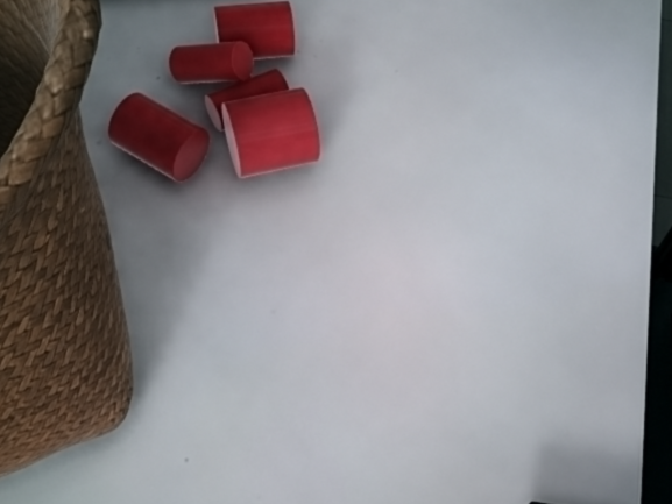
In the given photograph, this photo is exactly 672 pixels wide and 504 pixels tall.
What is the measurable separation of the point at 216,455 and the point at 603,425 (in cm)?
20.9

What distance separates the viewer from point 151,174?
1.811ft

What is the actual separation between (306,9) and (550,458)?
0.353m

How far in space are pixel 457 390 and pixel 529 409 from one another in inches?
1.60

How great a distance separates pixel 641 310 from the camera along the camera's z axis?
517mm

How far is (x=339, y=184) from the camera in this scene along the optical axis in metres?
0.555

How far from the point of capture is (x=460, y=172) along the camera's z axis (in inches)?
22.20

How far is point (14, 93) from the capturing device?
0.433 meters

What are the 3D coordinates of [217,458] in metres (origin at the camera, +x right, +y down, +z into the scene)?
(-0.061, 0.107, 0.459)

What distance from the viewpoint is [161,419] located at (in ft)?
1.539

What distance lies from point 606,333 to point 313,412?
6.92 inches

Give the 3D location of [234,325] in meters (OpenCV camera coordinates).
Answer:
(-0.057, 0.041, 0.500)

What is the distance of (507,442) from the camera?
470 mm

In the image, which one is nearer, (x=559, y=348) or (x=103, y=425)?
(x=103, y=425)

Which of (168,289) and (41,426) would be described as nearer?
(41,426)

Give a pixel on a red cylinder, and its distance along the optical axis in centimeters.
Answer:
[241,21], 57.6 centimeters

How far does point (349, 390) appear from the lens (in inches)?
18.99
